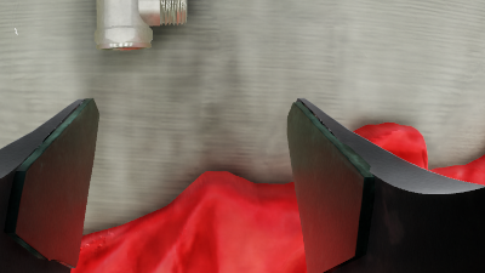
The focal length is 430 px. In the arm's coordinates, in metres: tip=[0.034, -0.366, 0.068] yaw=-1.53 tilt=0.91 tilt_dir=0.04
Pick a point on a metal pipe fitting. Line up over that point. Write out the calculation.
Metal pipe fitting: pixel (131, 18)
Going straight down, the gripper lands at: (193, 88)
Offset right in the image ≈ -0.026 m
Offset up in the image ≈ 0.032 m
Image right, in the arm's axes = (cos(yaw), sin(yaw)) = (cos(-1.53), sin(-1.53)) = (0.041, -0.999)
Image up, in the arm's axes = (-sin(yaw), cos(yaw)) = (0.999, 0.041)
Move = offset right × image right + offset up × image up = -0.026 × (0.041, -0.999) + 0.032 × (0.999, 0.041) = (0.031, 0.027) m
New position = tip + move = (0.034, -0.366) + (0.031, 0.027) = (0.065, -0.339) m
Length of the move = √(0.031² + 0.027²) = 0.041 m
Lined up before the move (within 0.02 m)? 0.041 ≥ 0.02, so no
